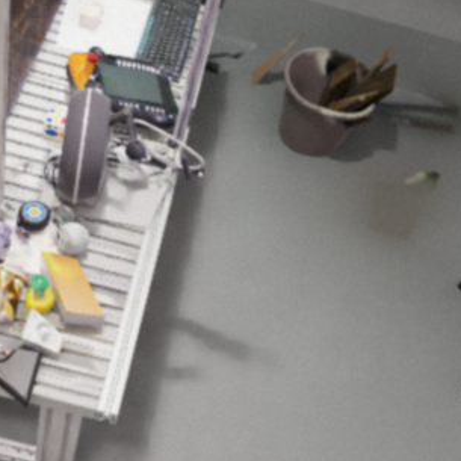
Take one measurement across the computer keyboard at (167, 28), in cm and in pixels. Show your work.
Physical size ≈ 14.0 cm
Edges: (146, 21), (191, 37)
Size in the image = √((191 − 146)² + (37 − 21)²) = 48 px
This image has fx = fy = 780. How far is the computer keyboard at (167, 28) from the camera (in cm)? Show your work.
Depth = focal length × physical size / size in the image = 780 × 14.0 / 48 = 227.5 cm
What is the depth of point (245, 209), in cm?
298.7
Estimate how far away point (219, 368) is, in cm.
255.7
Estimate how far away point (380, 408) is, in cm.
258.2
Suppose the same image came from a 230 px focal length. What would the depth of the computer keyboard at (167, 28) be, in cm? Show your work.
Depth = focal length × physical size / size in the image = 230 × 14.0 / 48 = 67.1 cm
